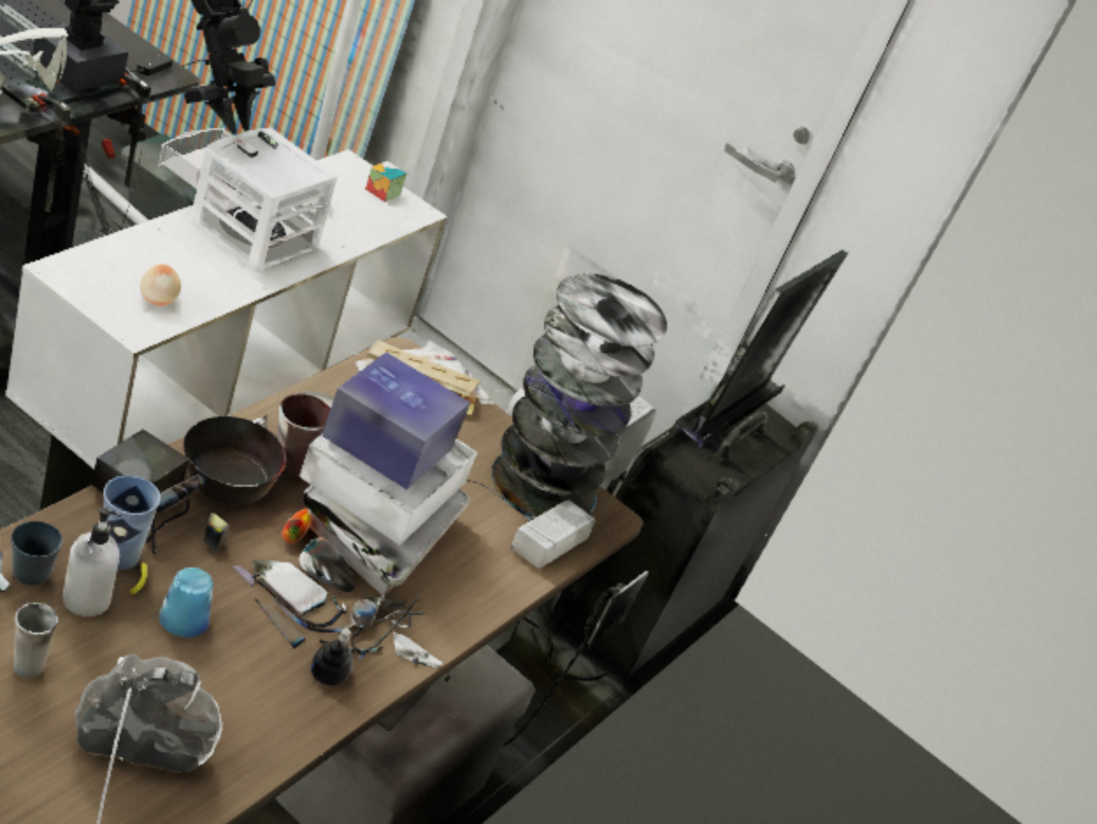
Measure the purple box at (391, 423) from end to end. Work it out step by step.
Actual span ≈ 18.7 cm
Edge pixels: (367, 465), (422, 372)
Span in pixels = √((422 - 367)² + (465 - 372)²) = 108 px
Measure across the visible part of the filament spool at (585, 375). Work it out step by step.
Actual span ≈ 19.4 cm
Edge pixels: (533, 354), (636, 397)
Span in pixels = √((636 - 533)² + (397 - 354)²) = 112 px
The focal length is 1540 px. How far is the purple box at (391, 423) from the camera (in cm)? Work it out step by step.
Depth = focal length · actual span / span in pixels = 1540 · 18.7 / 108 = 266.6 cm
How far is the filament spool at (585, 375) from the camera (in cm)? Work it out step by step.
Depth = focal length · actual span / span in pixels = 1540 · 19.4 / 112 = 266.7 cm
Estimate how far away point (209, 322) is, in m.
2.828
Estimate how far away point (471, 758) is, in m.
2.974
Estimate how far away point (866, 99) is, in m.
3.210
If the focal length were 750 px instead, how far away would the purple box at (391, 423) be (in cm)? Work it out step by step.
Depth = focal length · actual span / span in pixels = 750 · 18.7 / 108 = 129.9 cm
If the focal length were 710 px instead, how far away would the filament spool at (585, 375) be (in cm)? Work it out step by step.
Depth = focal length · actual span / span in pixels = 710 · 19.4 / 112 = 123.0 cm
